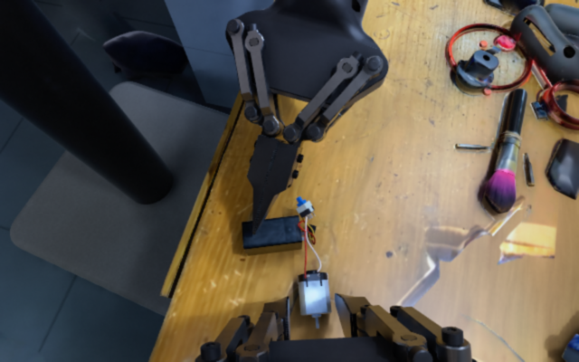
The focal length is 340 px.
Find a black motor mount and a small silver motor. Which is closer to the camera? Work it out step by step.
Black motor mount: pixel (473, 72), depth ≈ 28.6 cm
Small silver motor: pixel (314, 289), depth ≈ 21.9 cm
Depths: 21.9 < 28.6
Closer: small silver motor
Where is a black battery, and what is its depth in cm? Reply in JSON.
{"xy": [279, 241], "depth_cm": 22.2}
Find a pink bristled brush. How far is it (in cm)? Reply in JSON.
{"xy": [501, 177], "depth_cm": 24.9}
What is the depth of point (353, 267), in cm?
23.9
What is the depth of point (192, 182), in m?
0.933
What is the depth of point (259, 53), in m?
0.183
